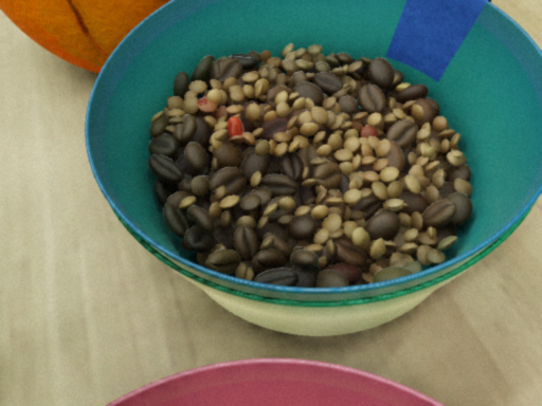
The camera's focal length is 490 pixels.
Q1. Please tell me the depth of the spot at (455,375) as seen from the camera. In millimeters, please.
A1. 134

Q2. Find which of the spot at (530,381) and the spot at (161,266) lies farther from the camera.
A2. spot at (161,266)

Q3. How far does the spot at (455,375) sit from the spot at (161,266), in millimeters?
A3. 94

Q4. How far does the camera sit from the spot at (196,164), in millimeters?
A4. 145

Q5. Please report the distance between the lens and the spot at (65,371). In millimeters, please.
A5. 144

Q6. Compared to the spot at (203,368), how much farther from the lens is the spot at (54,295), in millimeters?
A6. 66

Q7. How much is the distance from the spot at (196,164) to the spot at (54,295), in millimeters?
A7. 65

